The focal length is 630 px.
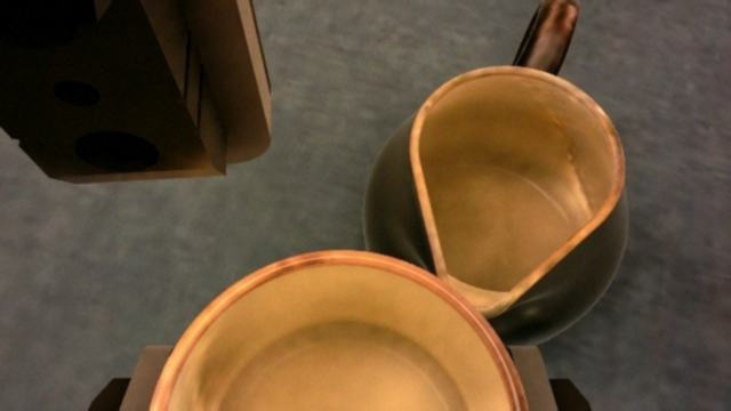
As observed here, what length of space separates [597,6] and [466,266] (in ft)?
0.50

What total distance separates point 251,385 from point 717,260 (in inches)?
7.64

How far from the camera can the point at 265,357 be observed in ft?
0.43

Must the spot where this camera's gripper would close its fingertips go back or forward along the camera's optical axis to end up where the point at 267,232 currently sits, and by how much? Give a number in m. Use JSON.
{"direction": "forward", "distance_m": 0.130}

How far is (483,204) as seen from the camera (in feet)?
0.81

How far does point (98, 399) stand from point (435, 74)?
210 millimetres

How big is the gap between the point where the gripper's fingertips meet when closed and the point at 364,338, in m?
0.02

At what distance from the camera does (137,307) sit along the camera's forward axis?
0.758 ft

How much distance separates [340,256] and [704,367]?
0.586 feet

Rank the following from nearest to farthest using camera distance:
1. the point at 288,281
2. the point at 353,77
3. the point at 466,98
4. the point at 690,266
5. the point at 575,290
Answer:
the point at 288,281 < the point at 575,290 < the point at 466,98 < the point at 690,266 < the point at 353,77

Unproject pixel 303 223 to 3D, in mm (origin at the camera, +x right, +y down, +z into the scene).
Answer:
(-24, 7, 247)

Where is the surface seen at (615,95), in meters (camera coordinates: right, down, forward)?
(0.109, -0.048, 0.274)

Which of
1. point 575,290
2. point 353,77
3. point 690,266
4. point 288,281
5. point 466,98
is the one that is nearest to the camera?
point 288,281

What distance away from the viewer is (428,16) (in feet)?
0.97

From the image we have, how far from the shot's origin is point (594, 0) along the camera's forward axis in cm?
29.9

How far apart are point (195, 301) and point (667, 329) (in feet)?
0.57

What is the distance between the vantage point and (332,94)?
0.27 meters

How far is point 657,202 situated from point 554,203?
0.142 feet

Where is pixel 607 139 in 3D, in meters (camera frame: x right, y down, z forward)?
(0.072, -0.019, 0.186)

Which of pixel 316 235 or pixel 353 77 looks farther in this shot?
pixel 353 77

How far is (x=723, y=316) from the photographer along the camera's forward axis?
9.06 inches

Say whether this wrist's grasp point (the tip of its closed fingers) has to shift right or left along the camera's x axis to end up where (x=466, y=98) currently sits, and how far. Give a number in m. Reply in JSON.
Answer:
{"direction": "right", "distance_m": 0.039}

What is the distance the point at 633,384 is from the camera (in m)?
0.22

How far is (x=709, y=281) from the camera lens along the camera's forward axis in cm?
23.6

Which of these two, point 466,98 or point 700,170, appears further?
point 700,170

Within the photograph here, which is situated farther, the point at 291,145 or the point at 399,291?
the point at 291,145

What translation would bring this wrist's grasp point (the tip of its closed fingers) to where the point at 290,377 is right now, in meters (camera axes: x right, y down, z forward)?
(-0.011, 0.002, 0.014)
